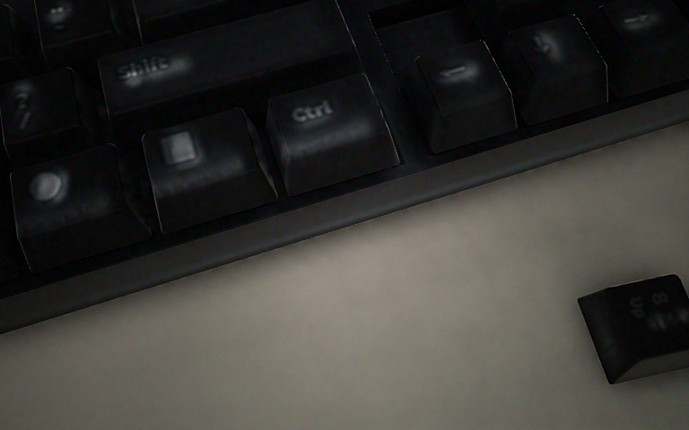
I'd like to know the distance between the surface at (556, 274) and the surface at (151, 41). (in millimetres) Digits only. 94
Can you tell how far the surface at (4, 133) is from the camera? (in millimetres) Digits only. 130
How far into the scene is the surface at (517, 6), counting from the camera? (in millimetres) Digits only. 141
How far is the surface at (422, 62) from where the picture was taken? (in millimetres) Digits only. 136
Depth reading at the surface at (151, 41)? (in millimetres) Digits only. 143
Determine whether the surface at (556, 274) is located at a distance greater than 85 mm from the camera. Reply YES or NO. YES
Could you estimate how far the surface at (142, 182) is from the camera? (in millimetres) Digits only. 144
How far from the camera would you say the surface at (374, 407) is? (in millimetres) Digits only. 132
